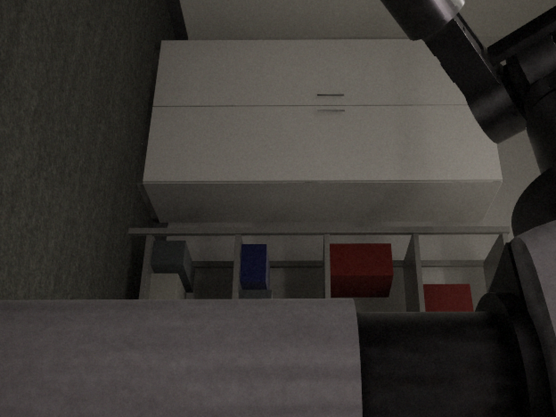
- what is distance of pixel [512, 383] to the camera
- 43.2 cm or so.
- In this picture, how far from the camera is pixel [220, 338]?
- Roughly 45.1 cm from the viewpoint.
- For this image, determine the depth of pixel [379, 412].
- Estimated at 43.0 cm.
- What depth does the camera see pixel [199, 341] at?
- Somewhere near 44.9 cm.
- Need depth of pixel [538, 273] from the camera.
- It's 45.4 cm away.
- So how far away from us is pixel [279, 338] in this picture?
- Roughly 44.9 cm from the viewpoint.
